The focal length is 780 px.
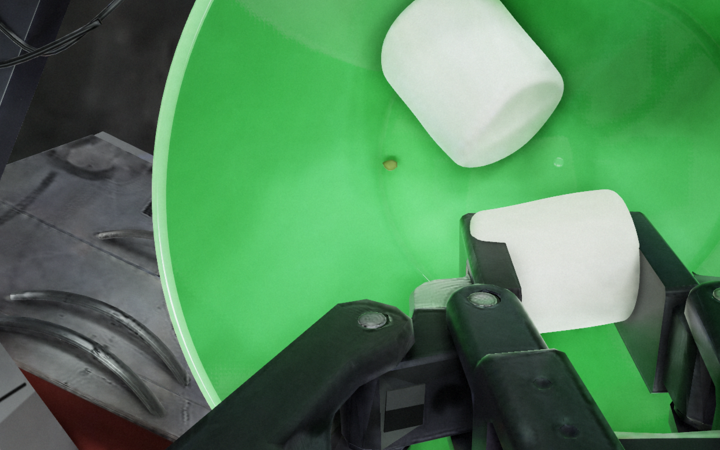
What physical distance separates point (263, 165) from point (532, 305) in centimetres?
6.2

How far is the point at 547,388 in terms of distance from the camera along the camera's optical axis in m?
0.095

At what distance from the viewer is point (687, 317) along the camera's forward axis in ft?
0.409

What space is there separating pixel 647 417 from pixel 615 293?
0.168 ft

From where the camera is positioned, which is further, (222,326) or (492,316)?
(222,326)

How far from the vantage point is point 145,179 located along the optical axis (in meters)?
0.879

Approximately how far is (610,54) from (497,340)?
9.8cm

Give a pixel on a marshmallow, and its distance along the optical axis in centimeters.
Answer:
(597, 269), 14.6 centimeters

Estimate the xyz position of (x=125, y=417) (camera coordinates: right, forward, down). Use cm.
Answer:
(-15.0, 50.0, 12.3)

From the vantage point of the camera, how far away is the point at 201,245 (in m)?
0.148

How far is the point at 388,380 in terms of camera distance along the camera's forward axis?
4.64 inches

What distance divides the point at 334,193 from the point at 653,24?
0.084 metres

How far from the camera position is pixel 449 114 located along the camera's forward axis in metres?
0.161

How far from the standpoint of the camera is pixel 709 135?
0.185m

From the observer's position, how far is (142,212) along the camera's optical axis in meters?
0.797

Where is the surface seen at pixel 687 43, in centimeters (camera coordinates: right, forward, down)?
(7.6, 18.0, -4.2)

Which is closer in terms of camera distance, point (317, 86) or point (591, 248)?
point (591, 248)

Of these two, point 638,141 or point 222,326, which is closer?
point 222,326
